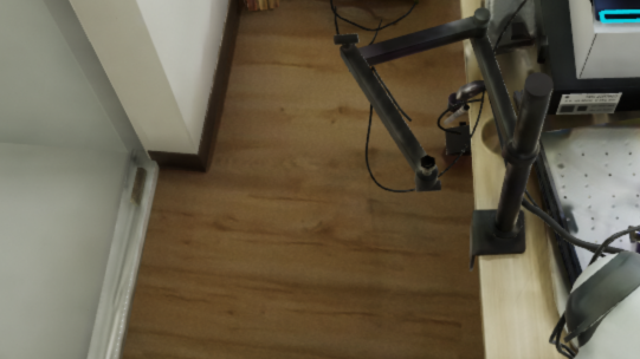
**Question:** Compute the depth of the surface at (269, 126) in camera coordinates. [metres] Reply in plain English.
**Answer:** Measured from the camera, the surface at (269, 126) is 2.54 m away.

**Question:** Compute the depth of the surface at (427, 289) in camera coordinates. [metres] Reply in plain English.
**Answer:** Measured from the camera, the surface at (427, 289) is 2.30 m away.

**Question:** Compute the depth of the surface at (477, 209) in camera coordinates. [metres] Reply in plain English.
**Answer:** Measured from the camera, the surface at (477, 209) is 1.51 m away.

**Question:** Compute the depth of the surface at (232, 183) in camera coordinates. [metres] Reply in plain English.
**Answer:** Measured from the camera, the surface at (232, 183) is 2.47 m away.

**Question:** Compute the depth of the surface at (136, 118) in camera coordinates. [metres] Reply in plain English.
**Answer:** Measured from the camera, the surface at (136, 118) is 2.26 m away.

